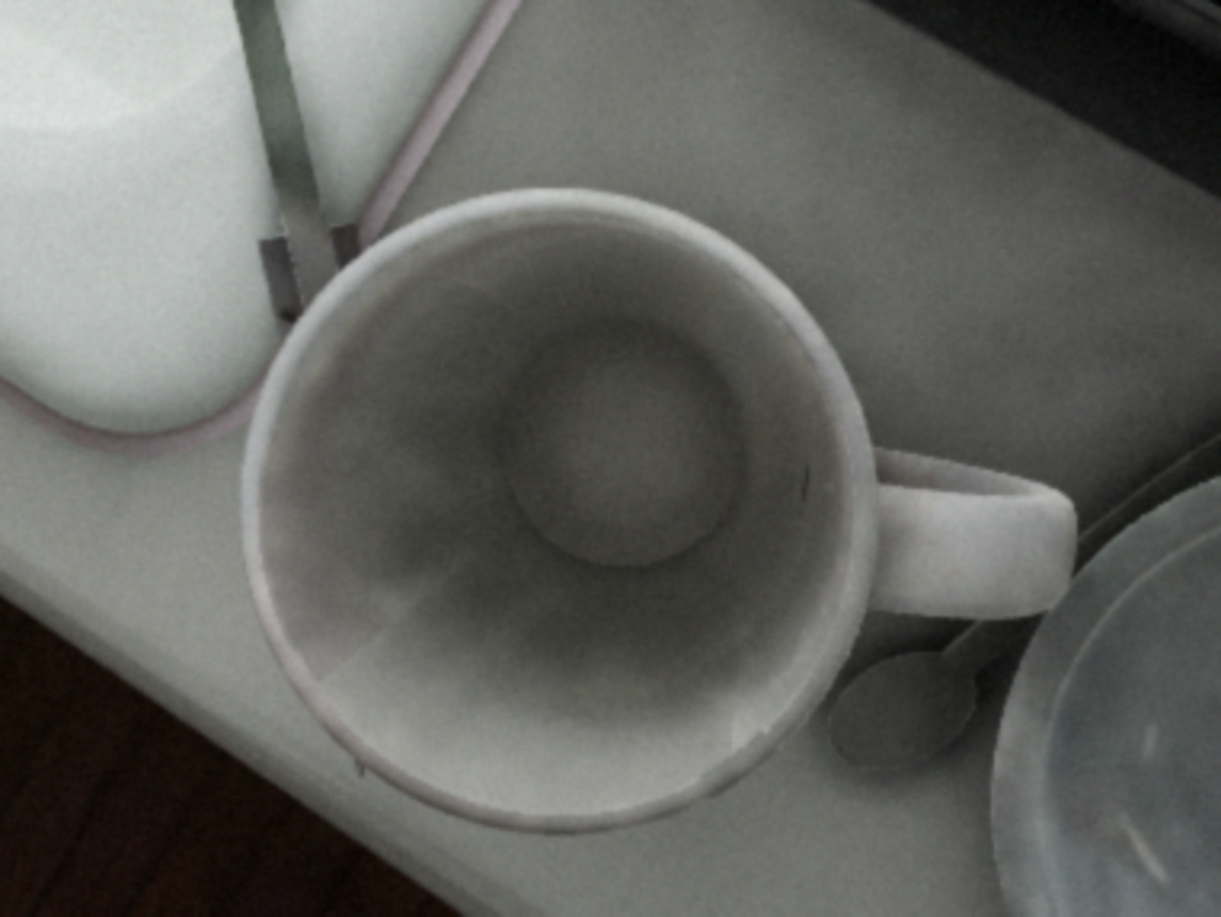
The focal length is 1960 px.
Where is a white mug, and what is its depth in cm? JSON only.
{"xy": [672, 535], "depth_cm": 42.2}
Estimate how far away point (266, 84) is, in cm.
42.4
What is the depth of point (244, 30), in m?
0.43
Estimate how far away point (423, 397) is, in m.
0.39
